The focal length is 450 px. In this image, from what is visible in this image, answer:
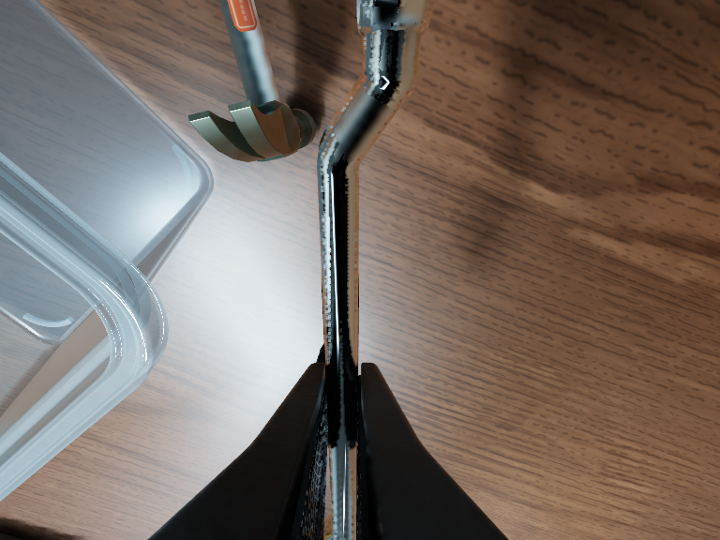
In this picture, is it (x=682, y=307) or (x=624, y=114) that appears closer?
(x=624, y=114)

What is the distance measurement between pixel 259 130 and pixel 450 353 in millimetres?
153

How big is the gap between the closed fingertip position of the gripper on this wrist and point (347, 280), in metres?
0.037

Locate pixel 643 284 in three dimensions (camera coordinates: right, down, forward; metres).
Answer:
(0.126, 0.006, 0.199)

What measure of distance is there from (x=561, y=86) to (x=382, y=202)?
0.259ft

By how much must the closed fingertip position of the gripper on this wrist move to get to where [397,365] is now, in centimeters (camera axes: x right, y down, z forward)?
(2.3, 2.4, 13.2)

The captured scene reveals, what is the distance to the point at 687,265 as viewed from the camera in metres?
0.193

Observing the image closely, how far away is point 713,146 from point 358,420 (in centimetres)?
17.7

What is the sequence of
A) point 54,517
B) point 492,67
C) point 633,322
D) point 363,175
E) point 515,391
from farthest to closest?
1. point 54,517
2. point 515,391
3. point 633,322
4. point 363,175
5. point 492,67

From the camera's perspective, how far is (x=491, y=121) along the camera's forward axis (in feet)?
0.559

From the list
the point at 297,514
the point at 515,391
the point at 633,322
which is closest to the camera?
the point at 297,514

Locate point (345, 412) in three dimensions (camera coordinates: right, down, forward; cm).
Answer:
(-0.3, 2.8, 8.9)

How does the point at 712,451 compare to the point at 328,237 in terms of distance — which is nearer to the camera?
the point at 328,237

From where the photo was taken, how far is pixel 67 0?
0.162 metres

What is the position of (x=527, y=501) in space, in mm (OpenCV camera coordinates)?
(104, 143, 277)

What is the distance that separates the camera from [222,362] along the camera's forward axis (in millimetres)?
241

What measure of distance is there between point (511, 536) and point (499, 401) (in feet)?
0.404

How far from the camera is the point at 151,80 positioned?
17.3 cm

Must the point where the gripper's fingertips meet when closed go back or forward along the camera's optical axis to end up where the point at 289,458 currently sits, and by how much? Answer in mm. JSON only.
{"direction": "back", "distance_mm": 40}

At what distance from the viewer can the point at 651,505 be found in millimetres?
270

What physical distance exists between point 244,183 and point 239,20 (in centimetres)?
7.1

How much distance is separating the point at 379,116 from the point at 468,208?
13.6 centimetres

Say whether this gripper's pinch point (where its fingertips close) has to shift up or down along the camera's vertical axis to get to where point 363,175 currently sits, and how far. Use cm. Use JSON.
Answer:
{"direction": "up", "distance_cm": 6.5}

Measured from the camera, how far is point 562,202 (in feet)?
0.602

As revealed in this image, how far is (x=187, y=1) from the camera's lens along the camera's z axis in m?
0.159

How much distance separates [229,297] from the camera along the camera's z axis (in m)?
0.220
